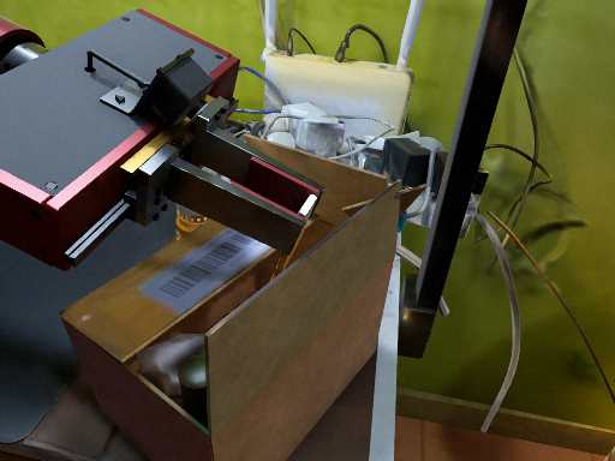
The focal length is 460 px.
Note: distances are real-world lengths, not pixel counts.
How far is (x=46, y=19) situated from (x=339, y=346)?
756mm

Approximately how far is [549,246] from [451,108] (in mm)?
315

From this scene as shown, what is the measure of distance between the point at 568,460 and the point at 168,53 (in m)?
1.235

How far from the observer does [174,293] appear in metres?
0.283

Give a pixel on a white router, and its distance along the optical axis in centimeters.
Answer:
(288, 72), 65.0 centimeters

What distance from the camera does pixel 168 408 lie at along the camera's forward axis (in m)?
0.236

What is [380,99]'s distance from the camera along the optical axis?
2.093ft

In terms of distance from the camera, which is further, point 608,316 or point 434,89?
point 608,316

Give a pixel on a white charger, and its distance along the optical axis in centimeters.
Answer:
[308,136], 54.4 centimeters

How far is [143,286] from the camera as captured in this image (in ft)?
0.959

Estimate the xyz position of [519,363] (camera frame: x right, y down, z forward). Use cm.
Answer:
(45.1, 28.2, 98.9)

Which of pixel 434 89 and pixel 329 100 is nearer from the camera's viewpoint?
pixel 329 100

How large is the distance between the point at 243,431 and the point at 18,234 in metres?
0.145

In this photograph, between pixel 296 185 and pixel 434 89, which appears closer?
pixel 296 185

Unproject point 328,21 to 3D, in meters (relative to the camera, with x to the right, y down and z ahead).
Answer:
(0.031, -0.305, 0.675)

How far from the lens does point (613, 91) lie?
65.9 cm

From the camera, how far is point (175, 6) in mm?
703

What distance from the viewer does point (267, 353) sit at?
22.8cm

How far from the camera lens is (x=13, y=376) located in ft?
1.179
